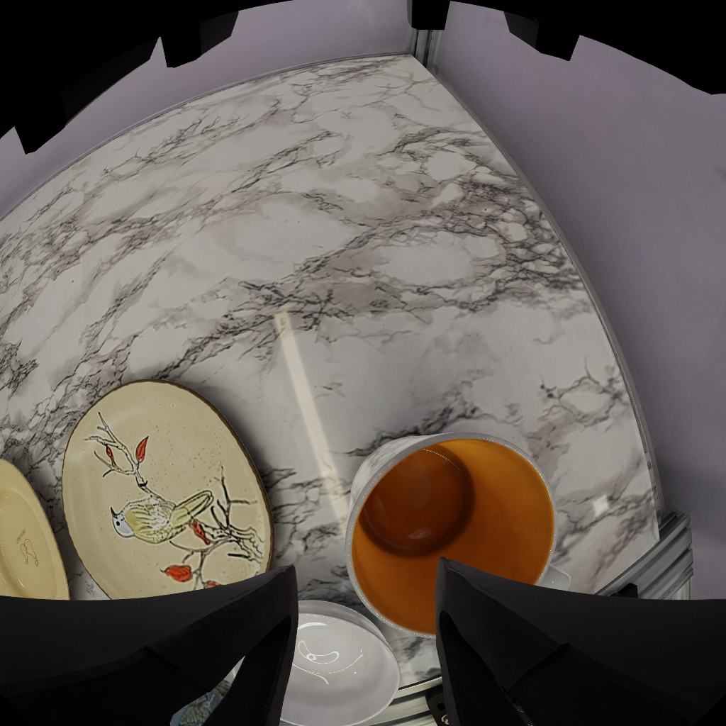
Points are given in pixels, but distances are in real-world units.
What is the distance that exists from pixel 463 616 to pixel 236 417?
22.2 centimetres

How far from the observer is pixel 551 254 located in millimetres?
276

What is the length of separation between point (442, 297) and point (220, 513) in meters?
0.236

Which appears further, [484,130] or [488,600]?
[484,130]

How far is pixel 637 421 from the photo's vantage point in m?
0.285

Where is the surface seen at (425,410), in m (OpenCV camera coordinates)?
(0.046, 0.034, 0.241)

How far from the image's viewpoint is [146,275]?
10.41 inches

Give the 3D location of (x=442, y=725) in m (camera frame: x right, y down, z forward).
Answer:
(0.069, 0.314, 0.164)

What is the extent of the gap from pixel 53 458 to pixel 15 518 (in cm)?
11.2

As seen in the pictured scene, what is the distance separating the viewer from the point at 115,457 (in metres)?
0.217

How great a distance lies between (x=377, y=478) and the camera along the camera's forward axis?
0.117m

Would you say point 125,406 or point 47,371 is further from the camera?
point 47,371

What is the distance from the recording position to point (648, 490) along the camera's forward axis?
0.225m

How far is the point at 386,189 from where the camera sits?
0.941 ft

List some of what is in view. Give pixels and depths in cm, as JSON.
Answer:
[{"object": "beige plate", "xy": [191, 491], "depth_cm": 21.5}]

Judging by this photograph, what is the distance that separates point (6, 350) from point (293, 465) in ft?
1.285

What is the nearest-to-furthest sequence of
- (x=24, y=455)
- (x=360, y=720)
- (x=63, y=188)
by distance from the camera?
(x=360, y=720) < (x=24, y=455) < (x=63, y=188)

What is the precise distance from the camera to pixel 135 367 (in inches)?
9.62
